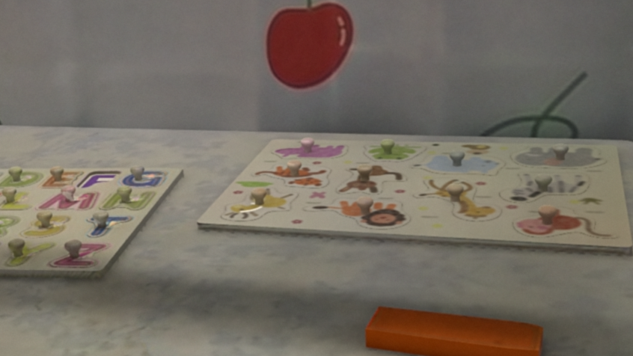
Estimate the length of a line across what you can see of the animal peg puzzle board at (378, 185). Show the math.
Real span ≈ 30.4 cm
Edges: (237, 177), (625, 200)
Apparent span = √((625 - 237)² + (200 - 177)²) = 389 px
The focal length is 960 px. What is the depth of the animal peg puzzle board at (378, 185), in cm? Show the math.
Depth = focal length × real span / apparent span = 960 × 30.4 / 389 = 75.0 cm
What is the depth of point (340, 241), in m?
0.691
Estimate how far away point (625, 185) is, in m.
0.741
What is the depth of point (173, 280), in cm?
65.6
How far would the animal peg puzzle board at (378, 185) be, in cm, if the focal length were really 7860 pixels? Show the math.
Depth = focal length × real span / apparent span = 7860 × 30.4 / 389 = 614.3 cm
